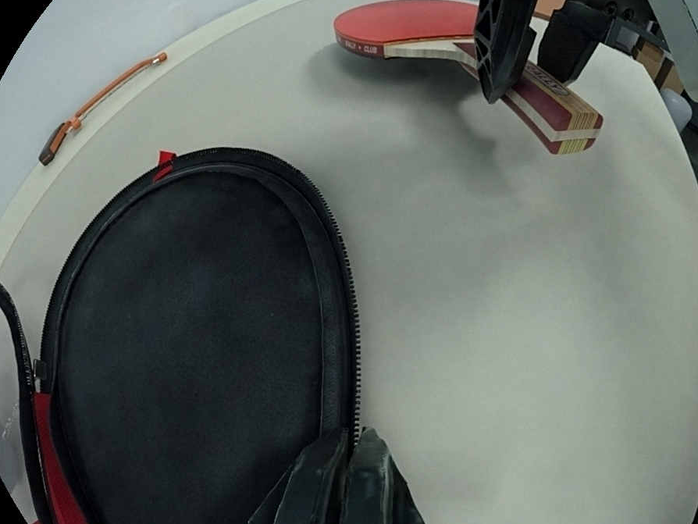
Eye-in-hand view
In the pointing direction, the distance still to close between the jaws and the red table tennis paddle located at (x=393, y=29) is 0.118 metres.
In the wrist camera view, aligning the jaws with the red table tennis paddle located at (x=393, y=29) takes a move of 0.012 metres right and 0.187 metres up.
